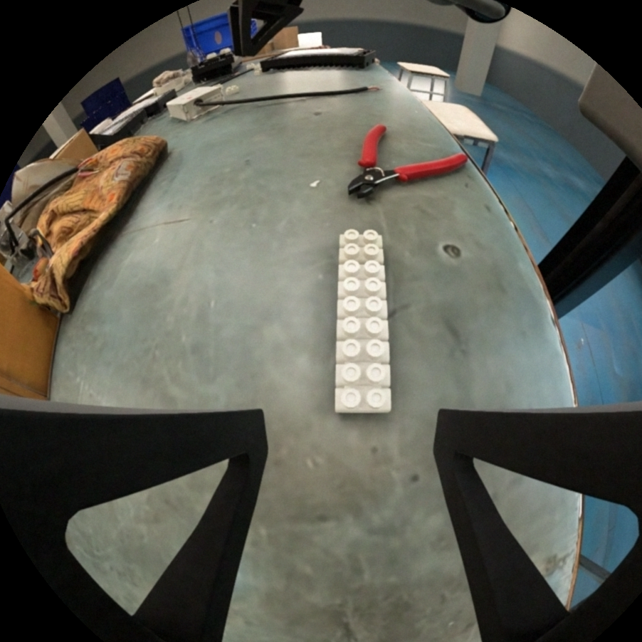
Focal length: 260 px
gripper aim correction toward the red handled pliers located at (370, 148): right: 1 inch; up: 7 inches
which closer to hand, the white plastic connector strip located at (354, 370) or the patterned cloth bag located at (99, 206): the white plastic connector strip
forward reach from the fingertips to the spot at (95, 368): 2 inches
